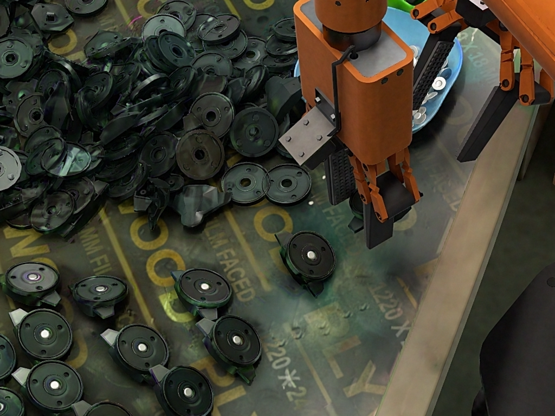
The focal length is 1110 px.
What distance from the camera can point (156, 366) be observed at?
2.763 feet

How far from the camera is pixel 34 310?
2.897ft

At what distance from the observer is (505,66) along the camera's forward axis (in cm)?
78.5

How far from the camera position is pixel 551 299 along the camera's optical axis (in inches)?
48.70

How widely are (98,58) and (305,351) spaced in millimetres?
354

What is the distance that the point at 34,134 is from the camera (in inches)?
39.47

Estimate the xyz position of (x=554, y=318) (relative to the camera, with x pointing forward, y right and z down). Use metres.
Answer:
(1.223, 0.306, 0.122)

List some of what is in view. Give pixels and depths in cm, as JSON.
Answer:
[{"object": "round cover", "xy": [249, 174], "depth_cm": 96.9}]

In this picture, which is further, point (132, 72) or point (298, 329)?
point (132, 72)

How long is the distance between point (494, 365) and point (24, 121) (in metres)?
0.56

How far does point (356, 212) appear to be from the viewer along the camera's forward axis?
827mm

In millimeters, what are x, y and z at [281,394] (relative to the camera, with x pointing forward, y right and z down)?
(849, 3, 143)

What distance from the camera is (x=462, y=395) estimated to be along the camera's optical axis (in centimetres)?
161.7

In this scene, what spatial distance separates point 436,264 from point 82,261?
296mm

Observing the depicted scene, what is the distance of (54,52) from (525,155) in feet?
3.06

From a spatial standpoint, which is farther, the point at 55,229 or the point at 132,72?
the point at 132,72

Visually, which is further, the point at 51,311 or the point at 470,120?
the point at 470,120

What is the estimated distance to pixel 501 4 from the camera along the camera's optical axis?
1.596 feet
